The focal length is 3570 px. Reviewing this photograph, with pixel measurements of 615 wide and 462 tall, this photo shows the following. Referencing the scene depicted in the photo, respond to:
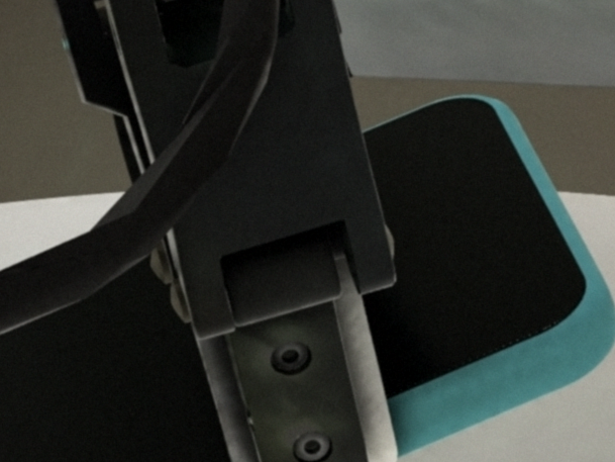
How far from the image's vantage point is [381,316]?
49.8cm

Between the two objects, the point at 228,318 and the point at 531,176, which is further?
the point at 531,176

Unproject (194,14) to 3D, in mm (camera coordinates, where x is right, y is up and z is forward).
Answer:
(-13, 25, 419)

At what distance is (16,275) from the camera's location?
32.4 centimetres

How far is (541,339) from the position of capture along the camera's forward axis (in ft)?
1.581

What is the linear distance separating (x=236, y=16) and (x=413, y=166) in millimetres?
174

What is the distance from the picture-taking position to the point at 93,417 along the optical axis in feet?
1.647

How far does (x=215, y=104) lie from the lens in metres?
0.344

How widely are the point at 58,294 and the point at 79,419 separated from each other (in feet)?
0.583

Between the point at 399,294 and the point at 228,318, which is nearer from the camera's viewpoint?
the point at 228,318

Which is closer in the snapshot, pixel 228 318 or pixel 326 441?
pixel 228 318

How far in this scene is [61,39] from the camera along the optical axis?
227.7 centimetres

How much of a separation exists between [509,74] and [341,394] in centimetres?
24.6

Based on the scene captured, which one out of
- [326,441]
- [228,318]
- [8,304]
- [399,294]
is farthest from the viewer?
[399,294]

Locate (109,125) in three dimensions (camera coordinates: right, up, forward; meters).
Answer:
(-0.120, 0.064, 2.172)

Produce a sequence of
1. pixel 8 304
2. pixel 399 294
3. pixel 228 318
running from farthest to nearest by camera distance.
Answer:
pixel 399 294
pixel 228 318
pixel 8 304

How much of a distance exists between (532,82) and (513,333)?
218 mm

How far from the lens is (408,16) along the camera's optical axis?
2.307 feet

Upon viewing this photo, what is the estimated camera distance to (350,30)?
0.714 meters

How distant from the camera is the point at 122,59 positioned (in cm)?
41.2

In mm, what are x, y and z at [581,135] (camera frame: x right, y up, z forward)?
(153, 53, 1991)

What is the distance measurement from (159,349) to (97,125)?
1672 mm

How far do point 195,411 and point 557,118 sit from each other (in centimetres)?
152.9
